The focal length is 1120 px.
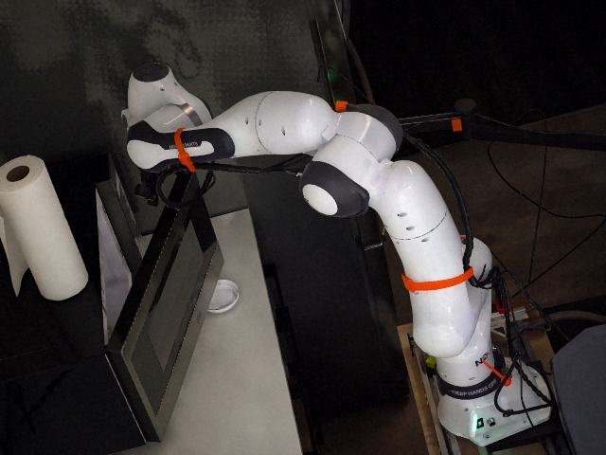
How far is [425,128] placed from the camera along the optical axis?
2285 millimetres

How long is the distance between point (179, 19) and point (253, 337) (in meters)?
0.692

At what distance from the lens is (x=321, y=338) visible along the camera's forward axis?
10.042ft

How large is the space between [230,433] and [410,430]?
43.08 inches

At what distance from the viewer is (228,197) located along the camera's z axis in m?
2.688

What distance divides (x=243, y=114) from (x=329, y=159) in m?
0.191

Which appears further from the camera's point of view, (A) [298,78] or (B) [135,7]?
(A) [298,78]

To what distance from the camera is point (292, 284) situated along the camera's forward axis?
2.910 m

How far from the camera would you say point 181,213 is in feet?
7.539

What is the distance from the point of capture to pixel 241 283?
252.4 cm

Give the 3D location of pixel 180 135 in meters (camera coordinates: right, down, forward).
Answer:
(-0.217, -0.164, 1.982)

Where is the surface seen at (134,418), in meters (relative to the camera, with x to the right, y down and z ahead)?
(-0.325, 0.369, 2.164)

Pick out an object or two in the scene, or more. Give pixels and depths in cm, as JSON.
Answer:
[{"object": "paper towel roll", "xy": [24, 198], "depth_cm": 197.2}]

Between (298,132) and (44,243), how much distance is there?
1.759 ft

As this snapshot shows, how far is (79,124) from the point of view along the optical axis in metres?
2.484

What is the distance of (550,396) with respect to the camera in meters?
2.228

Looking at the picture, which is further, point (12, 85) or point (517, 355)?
point (12, 85)

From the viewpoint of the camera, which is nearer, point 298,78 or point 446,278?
point 446,278
